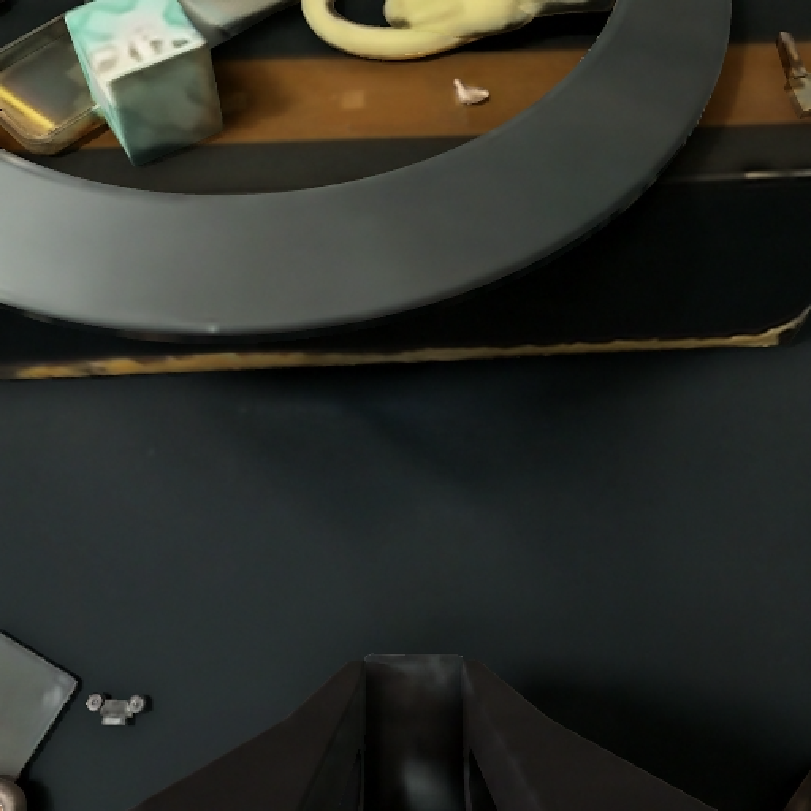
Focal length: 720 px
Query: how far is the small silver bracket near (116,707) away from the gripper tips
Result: 0.08 meters
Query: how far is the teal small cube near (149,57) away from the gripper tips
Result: 0.12 meters
